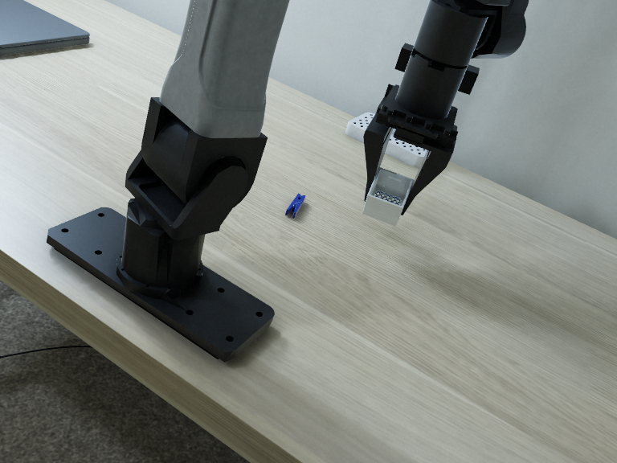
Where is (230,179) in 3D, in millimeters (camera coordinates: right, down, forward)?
(-56, -38, 422)

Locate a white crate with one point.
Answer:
[399,183]

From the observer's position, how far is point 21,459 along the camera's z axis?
1094mm

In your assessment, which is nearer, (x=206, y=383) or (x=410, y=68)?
(x=206, y=383)

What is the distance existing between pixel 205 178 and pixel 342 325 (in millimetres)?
188

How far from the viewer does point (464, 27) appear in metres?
0.53

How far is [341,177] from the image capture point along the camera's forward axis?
0.76m

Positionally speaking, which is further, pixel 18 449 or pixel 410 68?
pixel 18 449

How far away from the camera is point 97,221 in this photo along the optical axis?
1.716 ft

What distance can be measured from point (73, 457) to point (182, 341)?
83.8cm

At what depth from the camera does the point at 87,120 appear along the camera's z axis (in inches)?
27.84

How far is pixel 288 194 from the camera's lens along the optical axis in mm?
684

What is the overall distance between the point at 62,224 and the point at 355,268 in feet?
0.92

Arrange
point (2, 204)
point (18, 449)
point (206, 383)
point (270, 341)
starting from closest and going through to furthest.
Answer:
1. point (206, 383)
2. point (270, 341)
3. point (2, 204)
4. point (18, 449)

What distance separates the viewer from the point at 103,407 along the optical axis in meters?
1.23

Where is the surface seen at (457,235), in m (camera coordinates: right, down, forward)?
(0.181, 0.004, 0.707)

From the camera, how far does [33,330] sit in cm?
135.1

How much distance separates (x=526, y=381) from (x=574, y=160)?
0.44 meters
